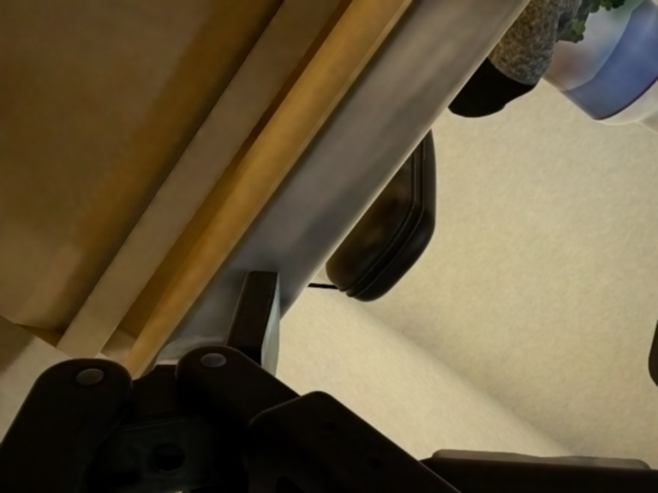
Distance from camera: which is greater, the spot at pixel x=366, y=74 or the spot at pixel x=530, y=460? Answer: the spot at pixel x=366, y=74
Measure how far the spot at pixel x=113, y=106 and the spot at pixel x=643, y=8 are from each other. Answer in centimeters. Answer: 36.0 cm
How much deeper does the spot at pixel x=643, y=8 sit in the image than the spot at pixel x=162, y=340? Answer in centimeters. Answer: 29.6 cm
Say which is more distant from the camera: the spot at pixel x=500, y=426 or the spot at pixel x=113, y=106. Answer: the spot at pixel x=500, y=426
How far is the spot at pixel x=518, y=106 from me, looking through this camera? Answer in centimeters. Answer: 88.4 cm
In three-dimensional space, how far apart are the spot at pixel x=162, y=340 and the spot at pixel x=530, y=460? Answer in centimeters. Answer: 10.5 cm
Work out how far the spot at pixel x=518, y=106 is from the spot at pixel x=366, y=74. Answer in centimeters. Answer: 78.9 cm
